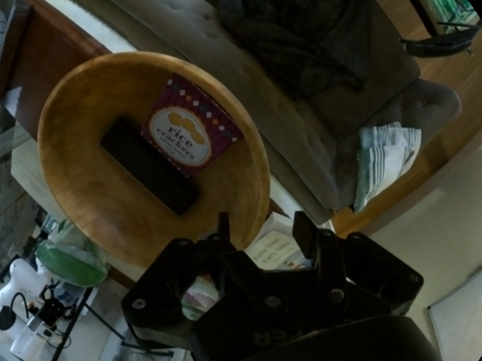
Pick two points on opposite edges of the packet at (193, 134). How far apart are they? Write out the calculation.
Actual span ≈ 8.2 cm
Edges: (157, 100), (218, 157)
Apparent span = √((218 - 157)² + (157 - 100)²) = 83 px
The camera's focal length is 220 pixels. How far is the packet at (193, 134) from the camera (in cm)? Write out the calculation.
Depth = focal length × actual span / apparent span = 220 × 8.2 / 83 = 21.7 cm
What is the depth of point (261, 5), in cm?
58.4
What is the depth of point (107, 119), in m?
0.27
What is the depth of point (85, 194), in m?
0.29
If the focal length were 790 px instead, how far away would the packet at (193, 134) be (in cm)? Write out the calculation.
Depth = focal length × actual span / apparent span = 790 × 8.2 / 83 = 78.0 cm
